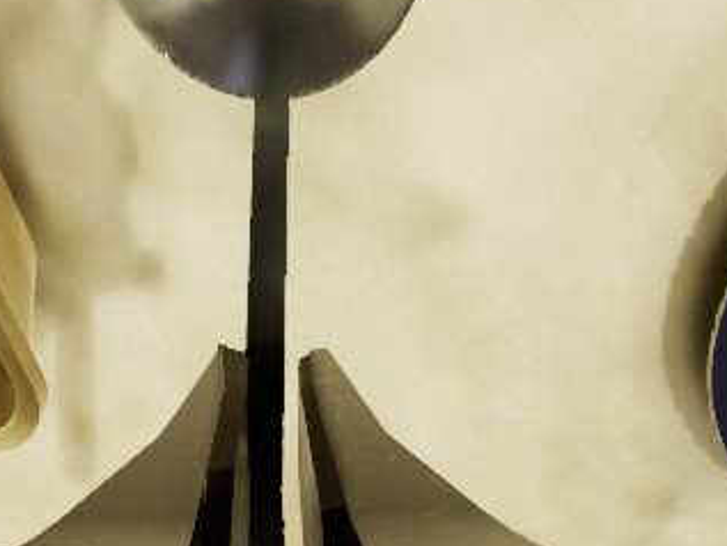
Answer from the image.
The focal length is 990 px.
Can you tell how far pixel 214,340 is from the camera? 275 mm
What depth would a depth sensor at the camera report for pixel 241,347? 276 mm
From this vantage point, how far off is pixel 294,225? 259 mm
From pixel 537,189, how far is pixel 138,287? 108 mm
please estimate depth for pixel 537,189 255 mm
